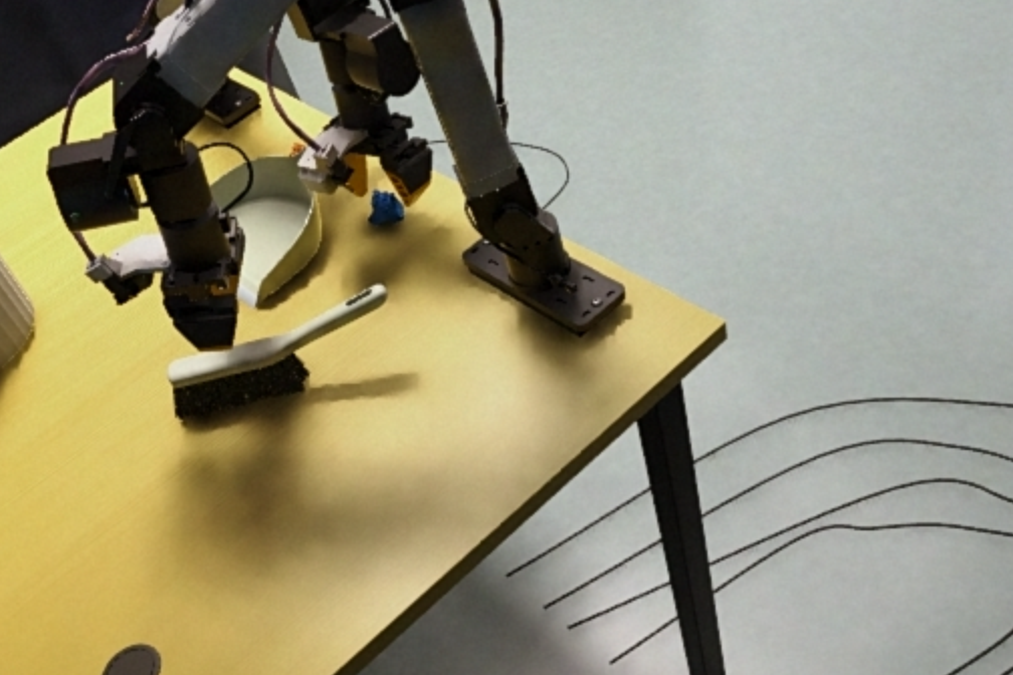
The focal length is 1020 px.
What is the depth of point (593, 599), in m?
1.718
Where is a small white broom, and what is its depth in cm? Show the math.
Pixel: (212, 380)
Edge pixels: (274, 335), (295, 391)
Span in the image = sqrt((295 - 274)^2 + (391 - 335)^2) = 60 px
Physical span ≈ 6.6 cm
Distance from the camera = focal length * physical span / span in the image = 1020 * 6.6 / 60 = 112.2 cm
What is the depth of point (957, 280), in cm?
196.1
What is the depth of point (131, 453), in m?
1.108
